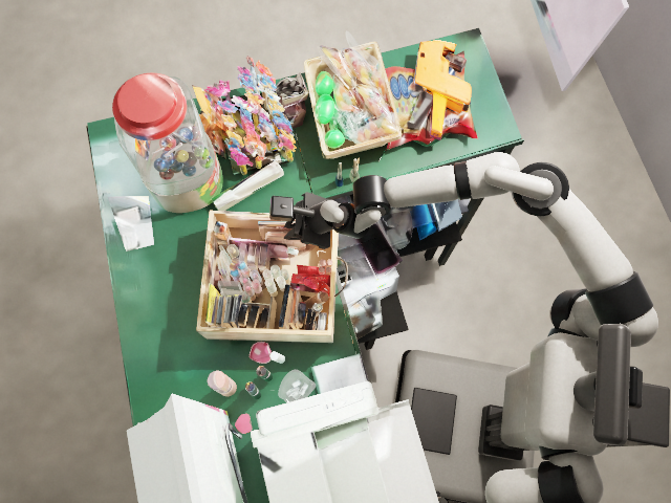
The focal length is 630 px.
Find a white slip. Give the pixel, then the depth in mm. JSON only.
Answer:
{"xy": [141, 228], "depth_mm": 1417}

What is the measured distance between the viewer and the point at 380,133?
1.394 meters

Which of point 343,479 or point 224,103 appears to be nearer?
point 343,479

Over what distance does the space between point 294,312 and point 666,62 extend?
6.255 feet

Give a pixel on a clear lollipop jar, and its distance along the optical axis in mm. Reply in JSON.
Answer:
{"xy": [188, 141], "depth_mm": 1178}

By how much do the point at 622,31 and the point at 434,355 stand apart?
154.5 centimetres

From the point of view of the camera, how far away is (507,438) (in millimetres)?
1368

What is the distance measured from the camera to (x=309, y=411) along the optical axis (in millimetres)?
1125

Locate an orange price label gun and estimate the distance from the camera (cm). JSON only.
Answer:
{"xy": [428, 80], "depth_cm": 145.5}

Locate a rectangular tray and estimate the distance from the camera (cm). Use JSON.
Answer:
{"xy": [374, 50], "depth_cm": 146.9}

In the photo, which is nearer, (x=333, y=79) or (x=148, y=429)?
(x=148, y=429)

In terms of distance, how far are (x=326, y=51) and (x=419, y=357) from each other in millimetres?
1181

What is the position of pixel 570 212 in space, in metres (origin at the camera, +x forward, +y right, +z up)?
(1.019, 0.379, 0.063)

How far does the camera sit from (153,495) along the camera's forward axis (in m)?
1.135

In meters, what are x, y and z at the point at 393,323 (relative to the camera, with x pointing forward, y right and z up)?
(1.997, 0.184, -0.227)

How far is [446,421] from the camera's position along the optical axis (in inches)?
84.40

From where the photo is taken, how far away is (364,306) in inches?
75.61

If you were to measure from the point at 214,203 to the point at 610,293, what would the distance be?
837 millimetres

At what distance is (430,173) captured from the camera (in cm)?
107.7

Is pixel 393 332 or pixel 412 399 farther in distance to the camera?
pixel 412 399

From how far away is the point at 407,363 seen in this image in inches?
87.83
